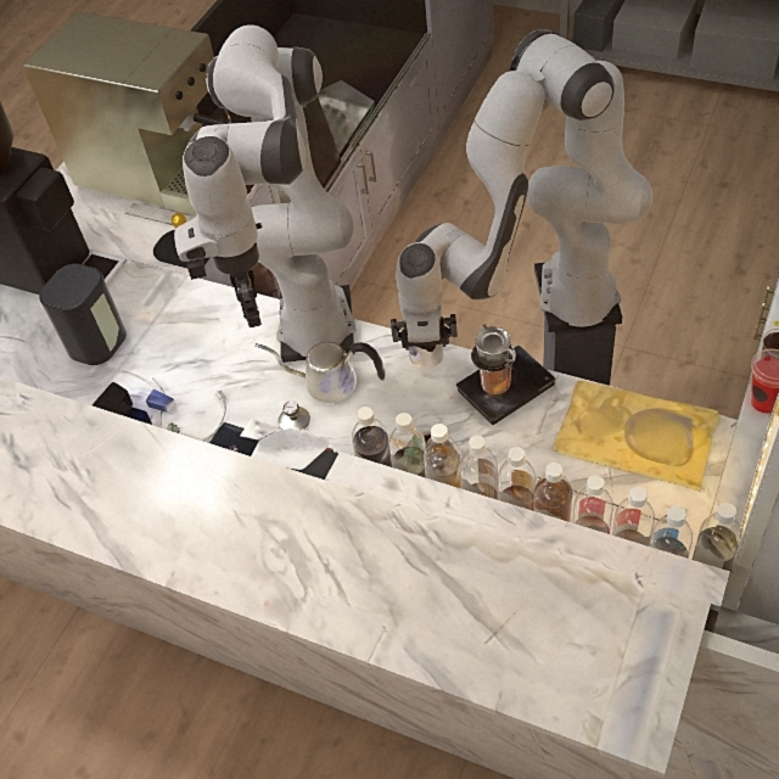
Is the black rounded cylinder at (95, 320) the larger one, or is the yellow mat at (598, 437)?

the yellow mat

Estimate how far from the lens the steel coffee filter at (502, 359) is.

approximately 7 feet

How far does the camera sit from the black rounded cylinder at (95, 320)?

approximately 8 feet

